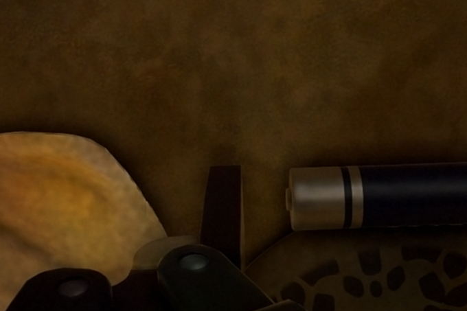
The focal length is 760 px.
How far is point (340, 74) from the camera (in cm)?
17.1
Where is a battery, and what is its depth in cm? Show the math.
Position in the image: (385, 191)
Edges: (399, 164), (402, 226)
Apparent size = sqrt((402 - 399)**2 + (226 - 164)**2) = 62 px
Actual size ~ 1.4 cm
Depth = focal length * actual size / apparent size = 760 * 1.4 / 62 = 17.2 cm
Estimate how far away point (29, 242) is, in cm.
17.6
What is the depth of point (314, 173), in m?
0.17
